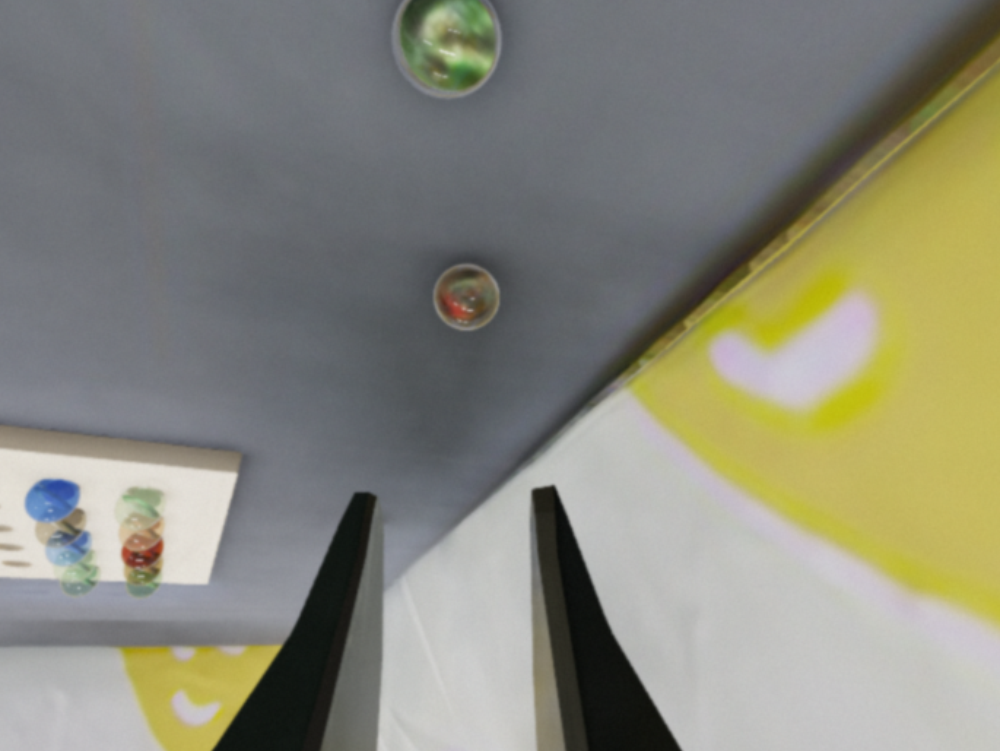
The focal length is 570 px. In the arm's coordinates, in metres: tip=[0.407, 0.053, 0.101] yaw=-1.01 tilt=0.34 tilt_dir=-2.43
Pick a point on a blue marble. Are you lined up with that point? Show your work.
Blue marble: pixel (47, 493)
Where the gripper would land: (454, 348)
Offset right in the picture ≈ -0.125 m
Offset up in the picture ≈ -0.049 m
Picture right, in the arm's axes = (cos(yaw), sin(yaw)) = (cos(-1.01), sin(-1.01)) = (0.532, -0.847)
Picture up, in the arm's axes = (-sin(yaw), cos(yaw)) = (0.847, 0.532)
Move = offset right × picture right + offset up × picture up = -0.125 × (0.532, -0.847) + (-0.049) × (0.847, 0.532) = (-0.108, 0.080) m
Target = tip + move = (0.407, 0.053) + (-0.108, 0.080) = (0.299, 0.133) m
Distance to move = √((-0.108)² + 0.080²) = 0.134 m
Lined up (within 0.02 m)? 0.134 ≥ 0.02, so no
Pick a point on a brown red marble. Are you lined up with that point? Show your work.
Brown red marble: pixel (464, 300)
Where the gripper would land: (454, 348)
Offset right in the picture ≈ 0.003 m
Offset up in the picture ≈ 0.033 m
Picture right, in the arm's axes = (cos(yaw), sin(yaw)) = (cos(-1.01), sin(-1.01)) = (0.532, -0.847)
Picture up, in the arm's axes = (-sin(yaw), cos(yaw)) = (0.847, 0.532)
Move = offset right × picture right + offset up × picture up = 0.003 × (0.532, -0.847) + 0.033 × (0.847, 0.532) = (0.030, 0.015) m
Target = tip + move = (0.407, 0.053) + (0.030, 0.015) = (0.437, 0.068) m
Distance to move = √(0.030² + 0.015²) = 0.034 m
Lined up (within 0.02 m)? 0.034 ≥ 0.02, so no
